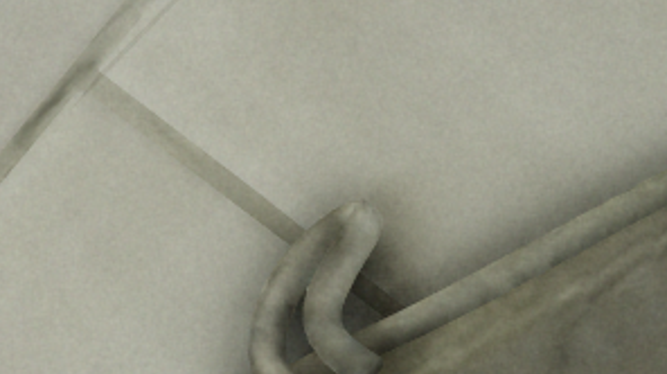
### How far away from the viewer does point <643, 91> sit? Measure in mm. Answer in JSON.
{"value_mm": 542}

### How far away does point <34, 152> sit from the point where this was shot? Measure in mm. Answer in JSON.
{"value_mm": 550}

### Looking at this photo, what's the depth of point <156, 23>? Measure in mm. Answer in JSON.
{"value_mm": 553}

